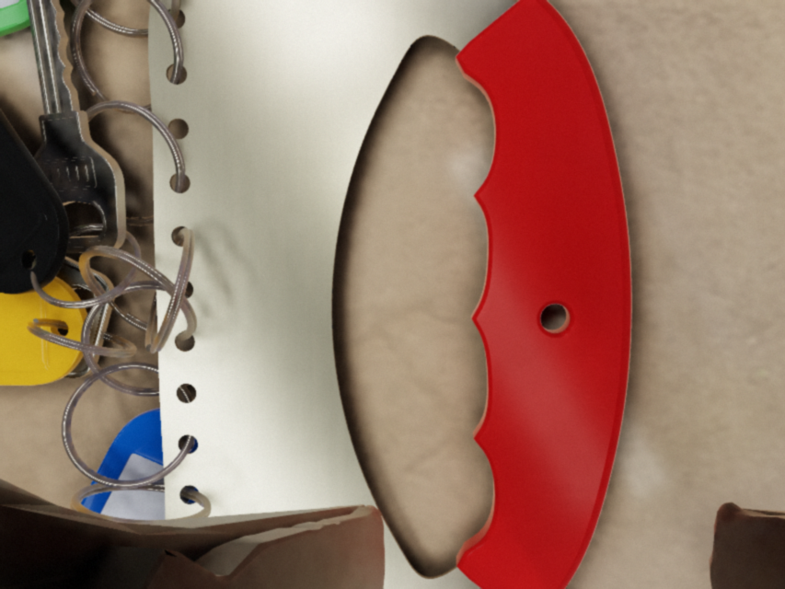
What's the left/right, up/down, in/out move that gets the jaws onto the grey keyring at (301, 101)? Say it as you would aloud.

four centimetres to the left, three centimetres up, six centimetres forward

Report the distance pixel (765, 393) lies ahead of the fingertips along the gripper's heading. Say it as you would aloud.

five centimetres

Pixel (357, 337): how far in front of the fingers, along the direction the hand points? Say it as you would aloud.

five centimetres

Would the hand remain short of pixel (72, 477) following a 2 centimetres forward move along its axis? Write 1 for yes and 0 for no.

1

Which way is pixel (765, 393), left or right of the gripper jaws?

right

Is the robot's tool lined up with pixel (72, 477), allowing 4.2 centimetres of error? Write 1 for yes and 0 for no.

0

